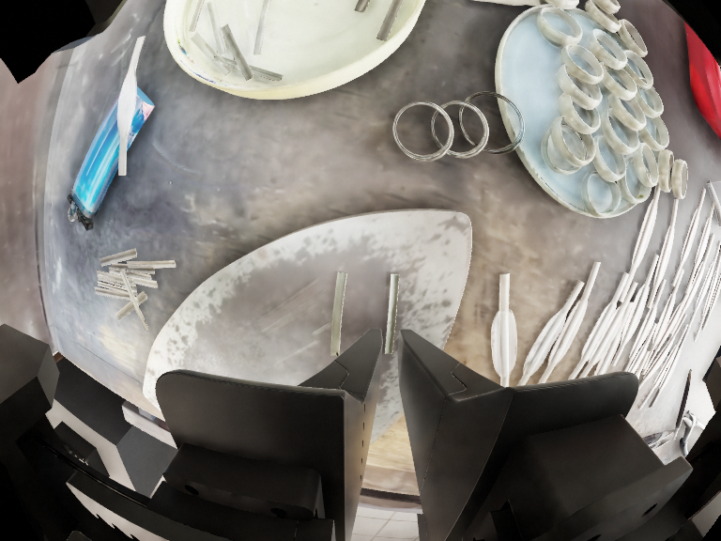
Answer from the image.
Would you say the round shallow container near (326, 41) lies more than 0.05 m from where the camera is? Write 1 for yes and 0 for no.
1
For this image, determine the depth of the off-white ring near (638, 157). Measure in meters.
approx. 0.085 m
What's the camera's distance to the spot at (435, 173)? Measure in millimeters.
approx. 105 mm
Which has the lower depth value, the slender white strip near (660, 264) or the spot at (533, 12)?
the spot at (533, 12)
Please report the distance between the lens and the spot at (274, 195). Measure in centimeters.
approx. 11.0 cm
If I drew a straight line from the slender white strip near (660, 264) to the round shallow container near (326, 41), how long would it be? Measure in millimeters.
approx. 198 mm
